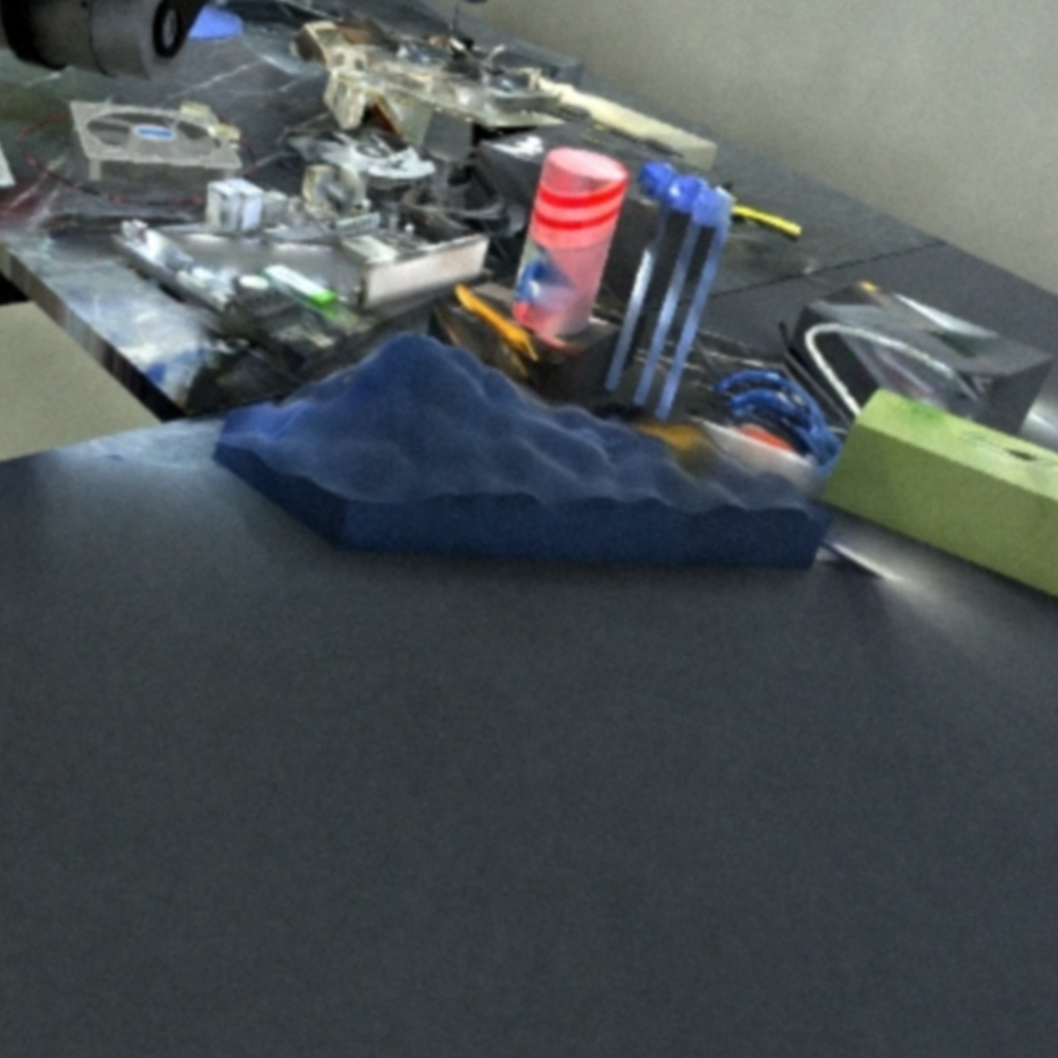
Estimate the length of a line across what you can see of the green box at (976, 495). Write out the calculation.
Real size ≈ 8.8 cm
Endpoints: (953, 555), (1002, 432)
Size in pixels = √((1002 − 953)² + (555 − 432)²) = 132 px
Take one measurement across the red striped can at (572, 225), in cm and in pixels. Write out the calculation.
Real size ≈ 11.9 cm
Endpoints: (547, 333), (590, 153)
Size in pixels = √((590 − 547)² + (333 − 153)²) = 185 px
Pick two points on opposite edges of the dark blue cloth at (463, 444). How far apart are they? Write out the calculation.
Real size ≈ 29.9 cm
Endpoints: (218, 435), (736, 456)
Size in pixels = √((736 − 218)² + (456 − 435)²) = 518 px
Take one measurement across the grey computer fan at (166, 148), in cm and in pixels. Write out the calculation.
Real size ≈ 12.9 cm
Endpoints: (73, 143), (236, 153)
Size in pixels = √((236 − 73)² + (153 − 143)²) = 163 px
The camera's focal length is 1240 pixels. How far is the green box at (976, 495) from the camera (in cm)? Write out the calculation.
Depth = focal length × real size / size in pixels = 1240 × 8.8 / 132 = 82.7 cm
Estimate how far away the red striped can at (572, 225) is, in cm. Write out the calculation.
Depth = focal length × real size / size in pixels = 1240 × 11.9 / 185 = 79.8 cm
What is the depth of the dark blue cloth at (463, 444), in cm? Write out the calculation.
Depth = focal length × real size / size in pixels = 1240 × 29.9 / 518 = 71.6 cm
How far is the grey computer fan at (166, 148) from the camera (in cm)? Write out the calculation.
Depth = focal length × real size / size in pixels = 1240 × 12.9 / 163 = 98.1 cm
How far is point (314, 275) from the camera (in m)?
0.90
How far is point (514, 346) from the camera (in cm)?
79.6
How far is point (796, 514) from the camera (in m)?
0.70
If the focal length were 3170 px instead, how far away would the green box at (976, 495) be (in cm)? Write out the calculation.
Depth = focal length × real size / size in pixels = 3170 × 8.8 / 132 = 211.3 cm
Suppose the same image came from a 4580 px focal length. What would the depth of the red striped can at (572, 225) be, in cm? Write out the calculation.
Depth = focal length × real size / size in pixels = 4580 × 11.9 / 185 = 294.6 cm
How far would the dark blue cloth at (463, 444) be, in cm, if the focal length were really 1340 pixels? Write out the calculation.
Depth = focal length × real size / size in pixels = 1340 × 29.9 / 518 = 77.3 cm
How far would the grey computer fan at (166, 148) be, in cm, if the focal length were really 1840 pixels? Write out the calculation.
Depth = focal length × real size / size in pixels = 1840 × 12.9 / 163 = 145.6 cm
